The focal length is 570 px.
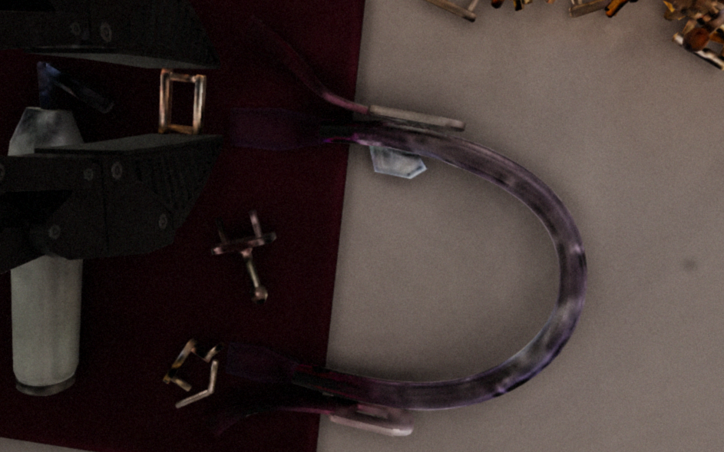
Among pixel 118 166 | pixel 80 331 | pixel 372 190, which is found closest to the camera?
pixel 118 166

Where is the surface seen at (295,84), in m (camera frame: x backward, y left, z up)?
(-0.226, 0.027, 0.057)

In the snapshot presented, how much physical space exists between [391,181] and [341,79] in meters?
0.046

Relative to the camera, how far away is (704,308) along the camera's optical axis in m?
0.229

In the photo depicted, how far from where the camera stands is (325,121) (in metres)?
0.221

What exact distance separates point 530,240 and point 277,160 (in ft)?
0.359

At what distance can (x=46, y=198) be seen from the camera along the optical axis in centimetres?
12.4

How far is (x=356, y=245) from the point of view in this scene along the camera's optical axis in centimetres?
24.2

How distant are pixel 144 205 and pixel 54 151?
0.025 metres

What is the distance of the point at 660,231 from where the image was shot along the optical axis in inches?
8.84

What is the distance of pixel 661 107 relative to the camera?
0.215m

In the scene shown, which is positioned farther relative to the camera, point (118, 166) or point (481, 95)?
point (481, 95)

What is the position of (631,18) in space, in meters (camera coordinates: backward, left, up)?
(-0.209, -0.101, 0.078)

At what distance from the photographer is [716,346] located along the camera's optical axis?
232mm

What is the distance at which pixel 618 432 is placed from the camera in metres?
0.245

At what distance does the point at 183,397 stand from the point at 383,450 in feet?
0.313

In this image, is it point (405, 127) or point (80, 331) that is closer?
point (405, 127)

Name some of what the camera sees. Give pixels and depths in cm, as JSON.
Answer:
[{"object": "metal clasp", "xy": [243, 243], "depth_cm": 23.4}]
